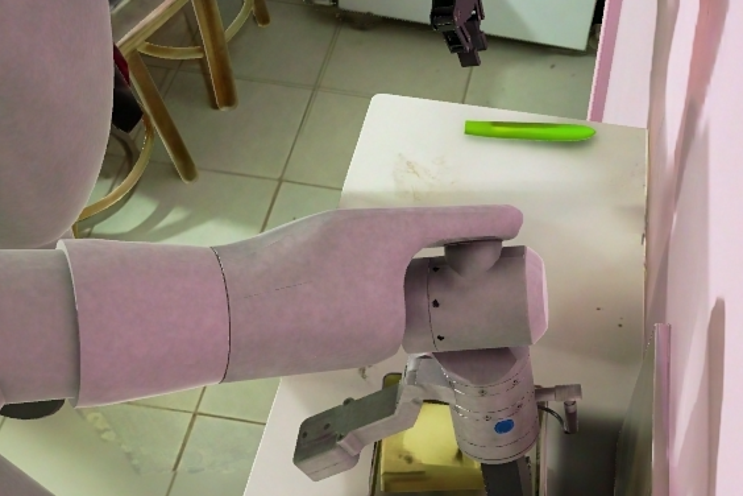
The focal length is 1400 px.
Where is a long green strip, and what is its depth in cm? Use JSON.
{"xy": [515, 132], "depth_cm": 145.9}
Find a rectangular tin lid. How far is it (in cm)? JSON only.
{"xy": [646, 414], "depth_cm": 105.2}
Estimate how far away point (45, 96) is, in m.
1.07
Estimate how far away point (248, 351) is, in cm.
76.2
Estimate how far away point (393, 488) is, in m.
1.13
